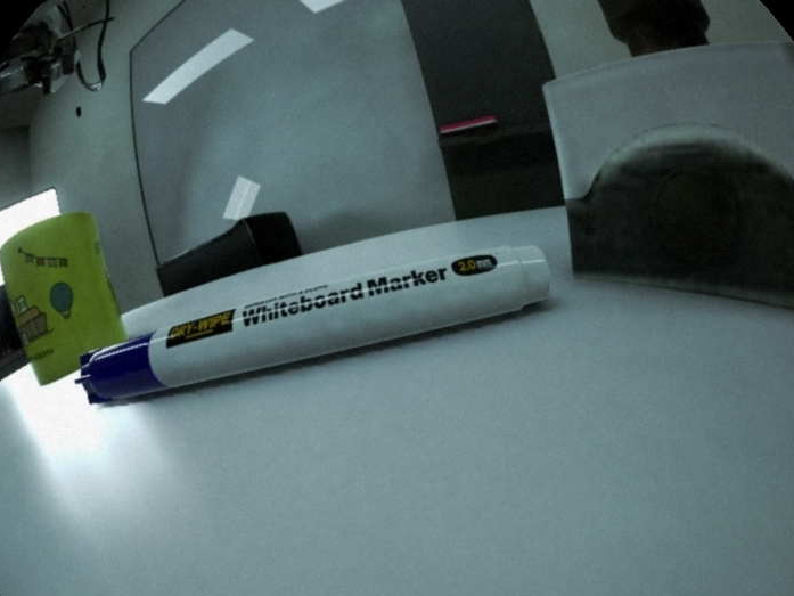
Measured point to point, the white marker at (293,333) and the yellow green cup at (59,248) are eight inches apart.
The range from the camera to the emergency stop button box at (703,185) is two inches.
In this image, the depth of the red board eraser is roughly twenty-four inches.
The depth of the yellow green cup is five inches.
